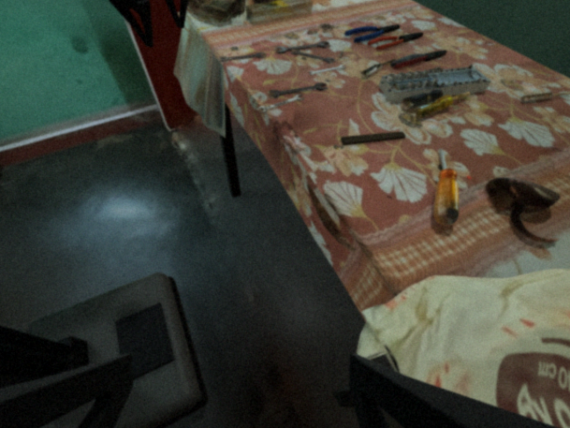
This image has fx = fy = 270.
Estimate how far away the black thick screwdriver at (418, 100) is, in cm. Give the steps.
Real size: about 8.5 cm
Endpoints: (401, 105), (443, 93)
Size in pixels = sqrt((443 - 401)^2 + (105 - 93)^2) = 44 px
Distance = focal length * real size / size in pixels = 270 * 8.5 / 44 = 52.2 cm
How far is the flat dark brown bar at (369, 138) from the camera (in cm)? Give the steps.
Real size: about 11.2 cm
Endpoints: (341, 141), (405, 135)
Size in pixels = sqrt((405 - 341)^2 + (141 - 135)^2) = 64 px
Distance = focal length * real size / size in pixels = 270 * 11.2 / 64 = 47.2 cm
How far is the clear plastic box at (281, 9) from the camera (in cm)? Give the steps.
Real size: about 18.7 cm
Endpoints: (246, 16), (312, 4)
Size in pixels = sqrt((312 - 246)^2 + (16 - 4)^2) = 67 px
Distance = focal length * real size / size in pixels = 270 * 18.7 / 67 = 75.4 cm
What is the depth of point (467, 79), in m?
0.556
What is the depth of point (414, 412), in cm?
6.3
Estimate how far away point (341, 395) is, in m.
0.866
